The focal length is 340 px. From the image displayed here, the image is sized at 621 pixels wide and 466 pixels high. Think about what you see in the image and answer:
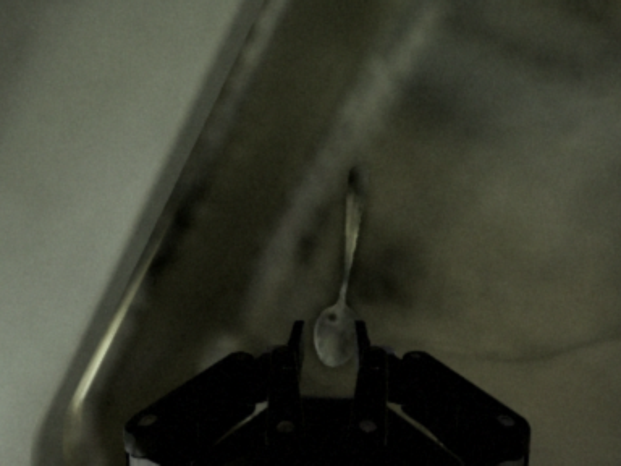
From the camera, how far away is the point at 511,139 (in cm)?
23.0

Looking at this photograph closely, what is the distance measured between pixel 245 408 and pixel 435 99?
0.742 ft

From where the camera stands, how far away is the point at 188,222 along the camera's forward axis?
0.159 m

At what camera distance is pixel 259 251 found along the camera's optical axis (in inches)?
10.22

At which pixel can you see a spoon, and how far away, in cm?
[329,347], 26.8 cm

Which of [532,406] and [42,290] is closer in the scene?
[42,290]

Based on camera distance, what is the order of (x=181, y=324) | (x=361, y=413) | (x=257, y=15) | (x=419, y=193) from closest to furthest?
(x=361, y=413) → (x=257, y=15) → (x=181, y=324) → (x=419, y=193)

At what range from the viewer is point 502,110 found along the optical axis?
0.755 feet

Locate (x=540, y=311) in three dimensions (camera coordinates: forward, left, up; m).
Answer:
(0.237, -0.166, -0.056)

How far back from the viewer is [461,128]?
23.7 centimetres

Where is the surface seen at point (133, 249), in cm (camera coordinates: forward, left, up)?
(14.6, 7.3, -0.7)

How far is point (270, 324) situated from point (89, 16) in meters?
0.220

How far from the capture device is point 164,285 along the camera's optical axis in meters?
0.170

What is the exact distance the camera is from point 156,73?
0.426 feet

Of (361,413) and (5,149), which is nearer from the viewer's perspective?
(361,413)

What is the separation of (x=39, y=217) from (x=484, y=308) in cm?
26.5

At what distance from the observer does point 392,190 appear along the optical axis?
25.1 cm

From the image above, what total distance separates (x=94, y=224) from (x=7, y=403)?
94 millimetres
